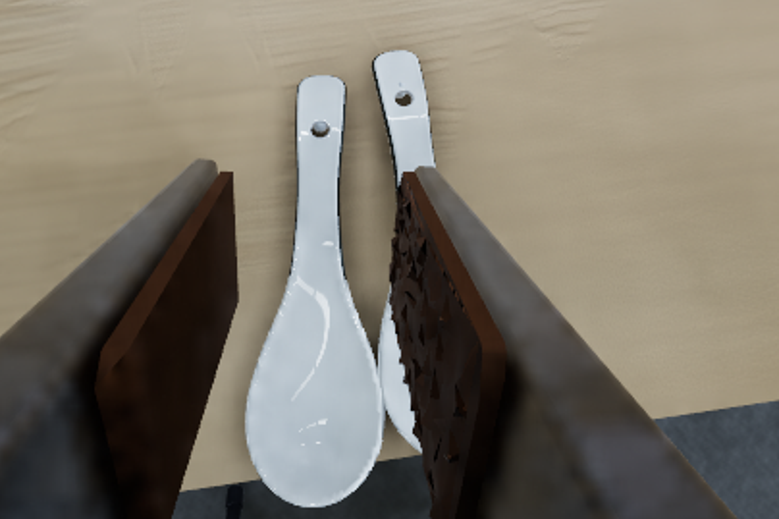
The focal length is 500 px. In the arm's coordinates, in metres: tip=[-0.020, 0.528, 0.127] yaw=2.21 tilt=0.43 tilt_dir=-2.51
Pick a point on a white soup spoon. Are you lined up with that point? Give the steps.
White soup spoon: at (328, 450)
Going straight down, the gripper lands at: (318, 237)
Gap right in the picture ≈ 0.005 m
Gap up in the picture ≈ -0.070 m
Picture right, in the arm's axes = (cos(yaw), sin(yaw)) = (cos(2.21), sin(2.21)) = (-0.597, 0.803)
Picture up, in the arm's axes = (-sin(yaw), cos(yaw)) = (-0.803, -0.597)
Move = gap right × picture right + gap up × picture up = 0.005 × (-0.597, 0.803) + (-0.070) × (-0.803, -0.597) = (0.053, 0.046) m
New position = tip + move = (-0.020, 0.528) + (0.053, 0.046) = (0.033, 0.574) m
Length of the move = √(0.053² + 0.046²) = 0.070 m
Lined up (within 0.02 m)? 0.070 ≥ 0.02, so no
